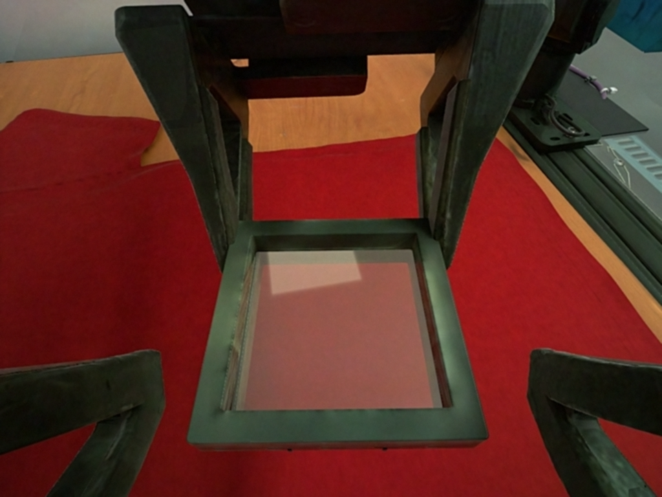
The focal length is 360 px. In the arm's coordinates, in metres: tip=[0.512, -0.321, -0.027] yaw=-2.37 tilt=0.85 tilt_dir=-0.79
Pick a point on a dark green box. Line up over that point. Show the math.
Dark green box: pixel (353, 292)
Going straight down, the gripper lands at: (343, 390)
Error right in the image ≈ 0.003 m
Error up in the image ≈ 0.030 m
Image right, in the arm's axes = (cos(yaw), sin(yaw)) = (cos(-2.37), sin(-2.37)) = (-0.717, -0.697)
Image up, in the arm's axes = (-sin(yaw), cos(yaw)) = (0.697, -0.717)
Move = error right × image right + error up × image up = 0.003 × (-0.717, -0.697) + 0.030 × (0.697, -0.717) = (0.019, -0.024) m
Target = tip + move = (0.512, -0.321) + (0.019, -0.024) = (0.531, -0.345) m
Length of the move = √(0.019² + (-0.024)²) = 0.031 m
Lined up before the move (within 0.02 m)? 0.031 ≥ 0.02, so no
